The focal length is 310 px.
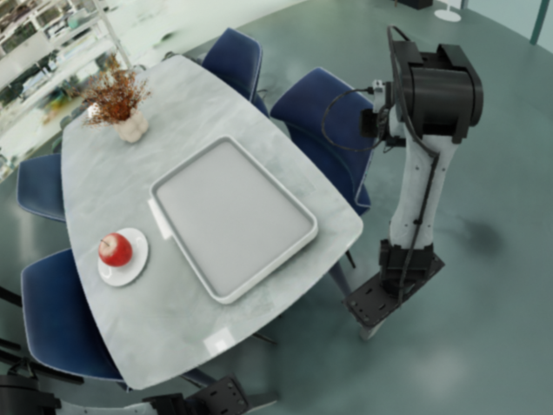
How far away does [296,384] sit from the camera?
1.111 metres

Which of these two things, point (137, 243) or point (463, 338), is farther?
point (463, 338)

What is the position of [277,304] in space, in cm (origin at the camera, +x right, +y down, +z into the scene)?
(0.2, 19.1, 58.7)

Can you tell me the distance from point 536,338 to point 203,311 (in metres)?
1.399

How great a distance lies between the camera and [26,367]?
0.891 m

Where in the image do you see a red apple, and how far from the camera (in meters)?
(112, 257), 0.633 meters

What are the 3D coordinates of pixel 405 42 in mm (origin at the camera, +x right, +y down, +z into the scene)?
(158, -202, 320)

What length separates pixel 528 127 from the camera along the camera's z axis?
60.62 inches

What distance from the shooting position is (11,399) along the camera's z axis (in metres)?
0.166

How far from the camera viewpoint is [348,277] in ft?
4.311

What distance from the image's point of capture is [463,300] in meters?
1.142

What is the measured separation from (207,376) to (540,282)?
4.904 feet

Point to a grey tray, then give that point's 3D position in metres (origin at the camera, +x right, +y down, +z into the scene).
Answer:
(229, 188), at (-0.112, -0.046, 0.740)

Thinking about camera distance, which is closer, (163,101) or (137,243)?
(137,243)

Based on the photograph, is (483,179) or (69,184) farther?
(483,179)

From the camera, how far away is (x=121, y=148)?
0.942 metres

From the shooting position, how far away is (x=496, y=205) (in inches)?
52.31

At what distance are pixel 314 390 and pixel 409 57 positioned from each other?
3.929ft

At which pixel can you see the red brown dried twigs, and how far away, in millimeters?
(126, 109), 859 millimeters

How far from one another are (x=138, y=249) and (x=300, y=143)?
67.4cm
